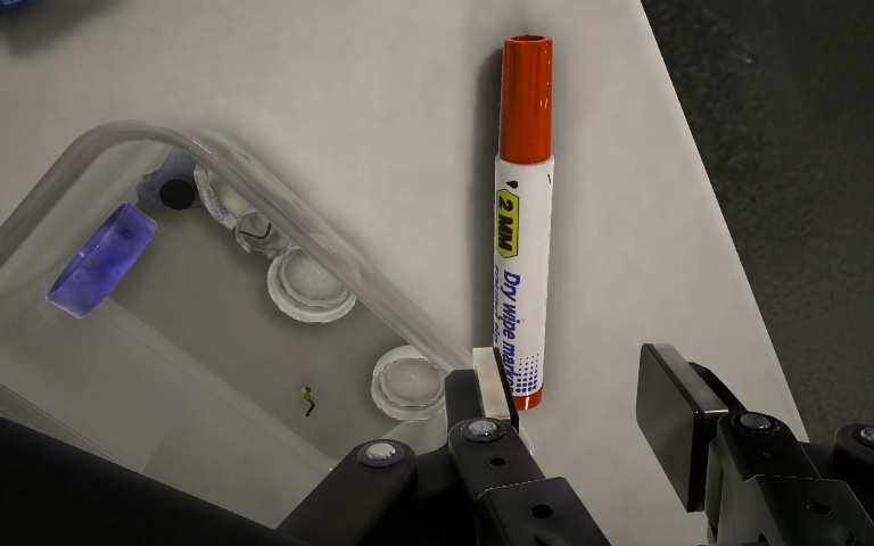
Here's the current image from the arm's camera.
Input: Between the black disc and the spot at (706, 211), which sits closer to the tool tip?
Output: The spot at (706, 211) sits closer.
Input: Quick one: fingertip distance to the spot at (25, 11)?
Output: That's about 19.4 centimetres.
Input: Left or right of the gripper: the spot at (374, 242)?
Output: I'm going with left.
Input: tcp to the spot at (374, 242) along the approach axis, how far
Output: 8.5 centimetres more.
Input: Identify whether the end effector should move up or down in the wrist image to point at the spot at (374, 242).
Output: Head up to aim at the spot at (374, 242).
